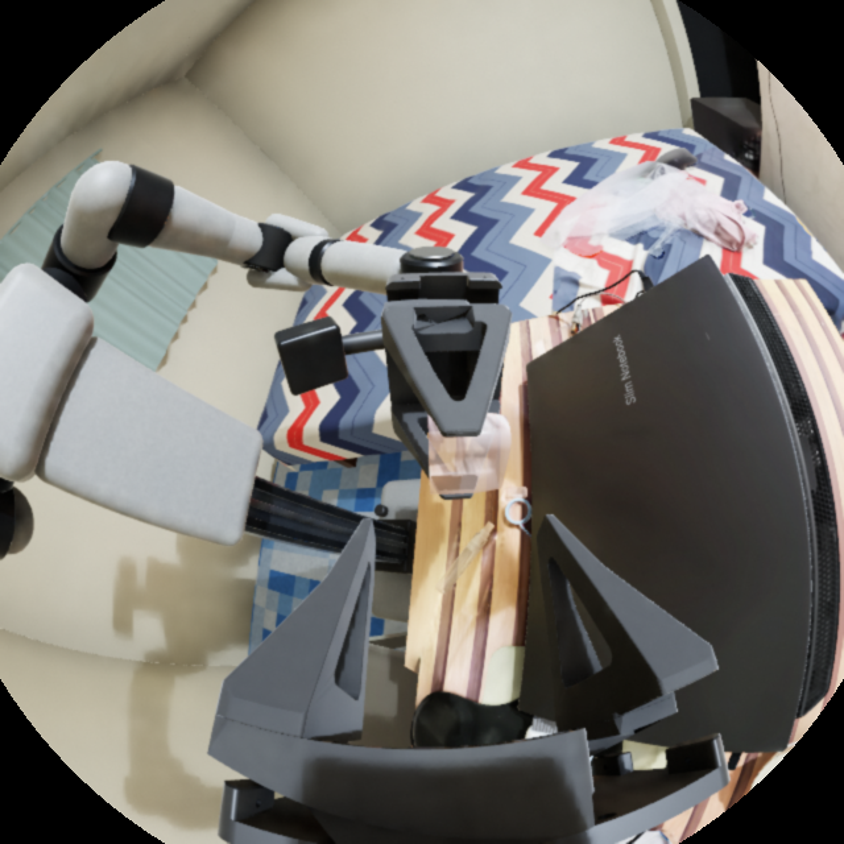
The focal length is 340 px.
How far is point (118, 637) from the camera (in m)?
0.811
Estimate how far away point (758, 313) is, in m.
0.150
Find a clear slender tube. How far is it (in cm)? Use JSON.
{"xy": [451, 576], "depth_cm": 31.1}
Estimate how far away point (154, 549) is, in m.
1.107
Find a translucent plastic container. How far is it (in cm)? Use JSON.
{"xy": [458, 468], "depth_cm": 13.6}
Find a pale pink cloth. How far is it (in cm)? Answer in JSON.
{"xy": [707, 215], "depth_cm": 50.5}
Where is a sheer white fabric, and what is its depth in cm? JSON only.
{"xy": [615, 202], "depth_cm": 68.9}
